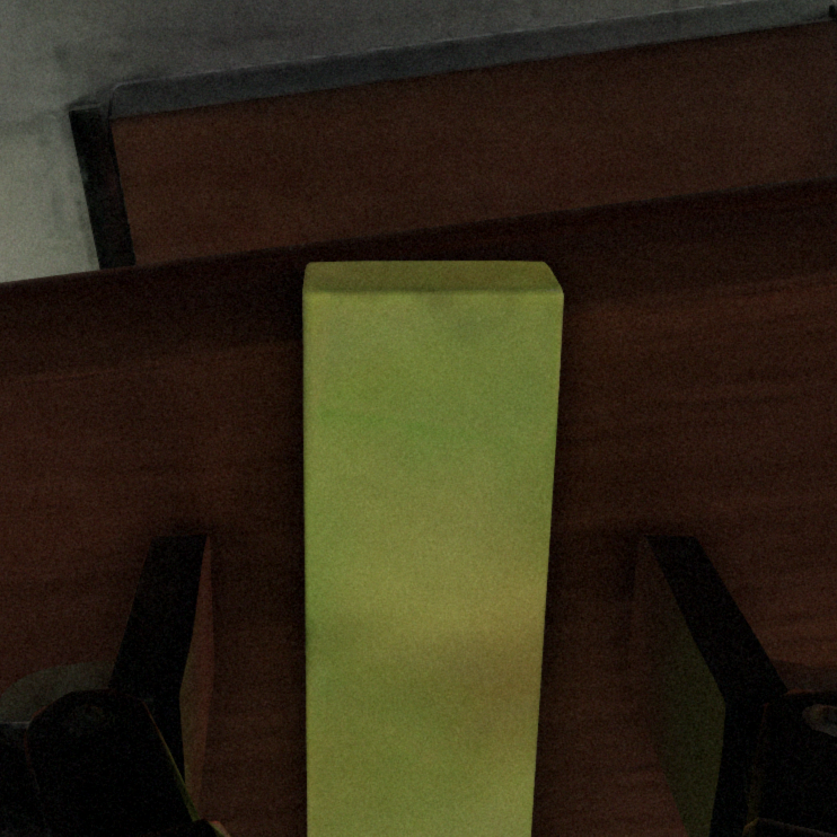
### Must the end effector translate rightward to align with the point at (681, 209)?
yep

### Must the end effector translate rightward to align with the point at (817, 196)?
yep

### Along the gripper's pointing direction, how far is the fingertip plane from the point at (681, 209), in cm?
1.2 centimetres

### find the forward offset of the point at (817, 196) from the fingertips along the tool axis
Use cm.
1.1 centimetres

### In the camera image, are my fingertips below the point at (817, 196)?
yep

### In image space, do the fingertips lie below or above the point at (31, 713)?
above

